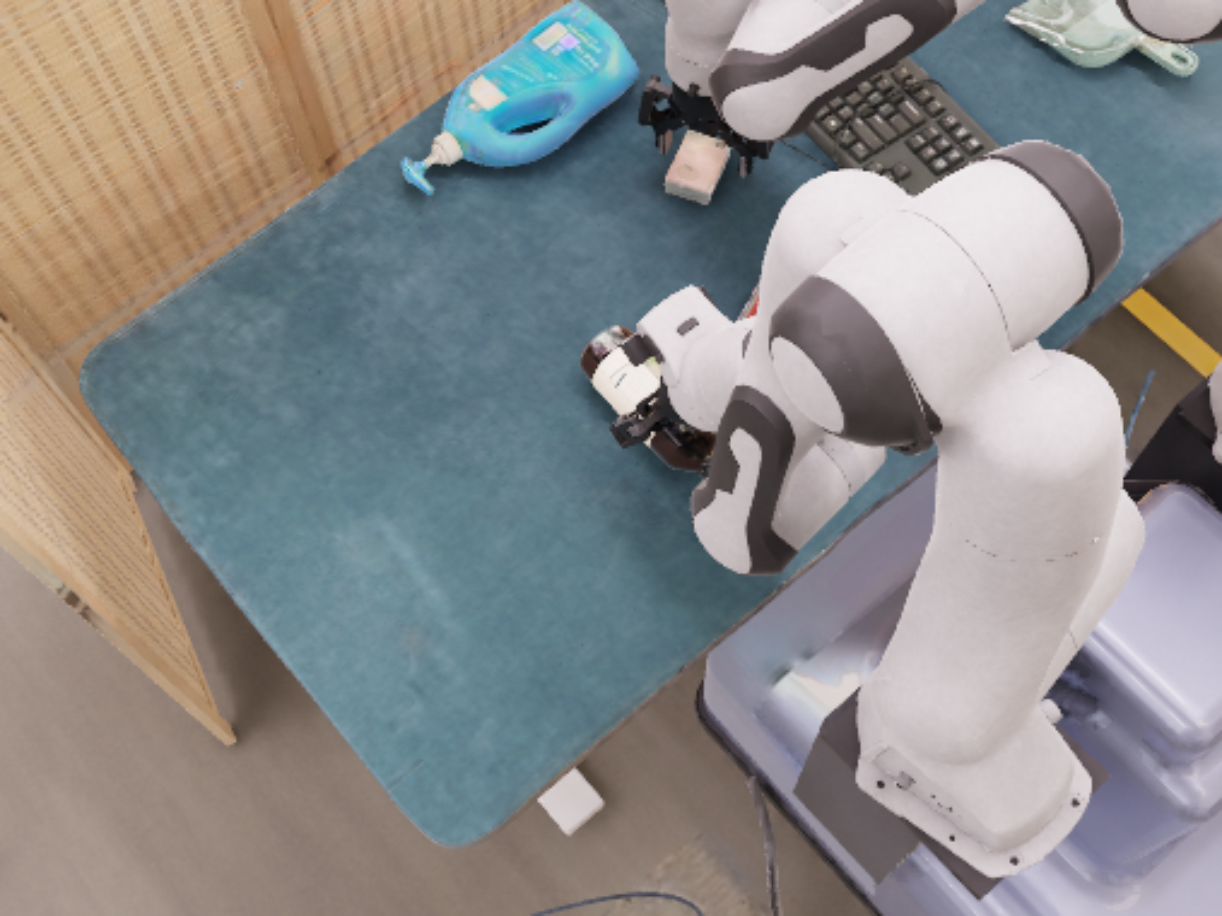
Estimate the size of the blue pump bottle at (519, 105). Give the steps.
Actual size ~ 22.6 cm
Endpoints: (460, 151), (616, 33)
Size in the image = sqrt((616 - 460)**2 + (151 - 33)**2) = 196 px
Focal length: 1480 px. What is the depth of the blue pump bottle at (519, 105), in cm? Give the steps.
Distance from the camera = focal length * actual size / size in the image = 1480 * 22.6 / 196 = 170.7 cm
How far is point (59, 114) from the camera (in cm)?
178.5
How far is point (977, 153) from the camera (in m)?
1.64
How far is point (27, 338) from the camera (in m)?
2.05
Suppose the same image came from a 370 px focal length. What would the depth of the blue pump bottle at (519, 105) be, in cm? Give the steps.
Distance from the camera = focal length * actual size / size in the image = 370 * 22.6 / 196 = 42.7 cm
